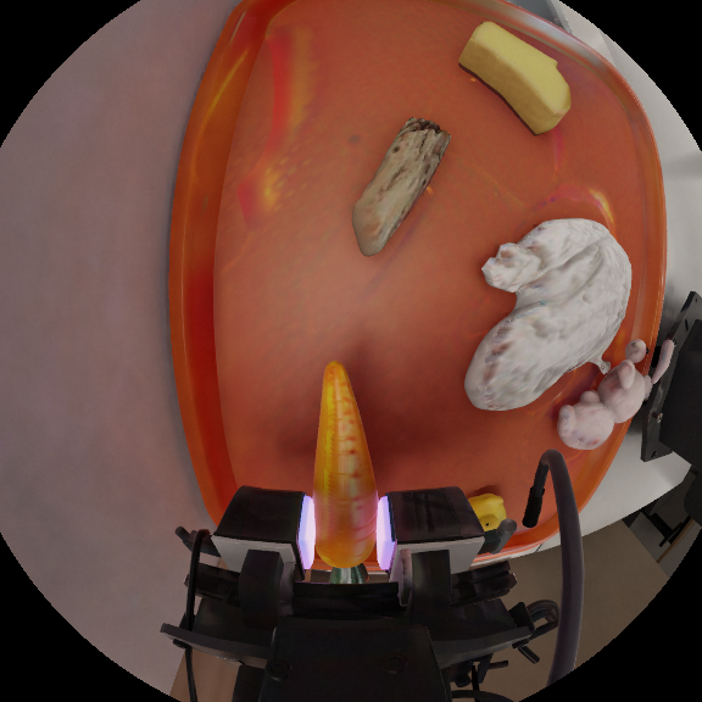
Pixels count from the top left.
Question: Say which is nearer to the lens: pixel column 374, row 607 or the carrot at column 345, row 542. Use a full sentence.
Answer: In the depth comparison of pixel column 374, row 607 and the carrot at column 345, row 542, the closer one is pixel column 374, row 607.

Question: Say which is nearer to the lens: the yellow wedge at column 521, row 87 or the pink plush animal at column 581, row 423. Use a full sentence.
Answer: In the depth comparison of the yellow wedge at column 521, row 87 and the pink plush animal at column 581, row 423, the closer one is the yellow wedge.

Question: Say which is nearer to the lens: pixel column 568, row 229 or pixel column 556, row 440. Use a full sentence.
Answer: In the depth comparison of pixel column 568, row 229 and pixel column 556, row 440, the closer one is pixel column 568, row 229.

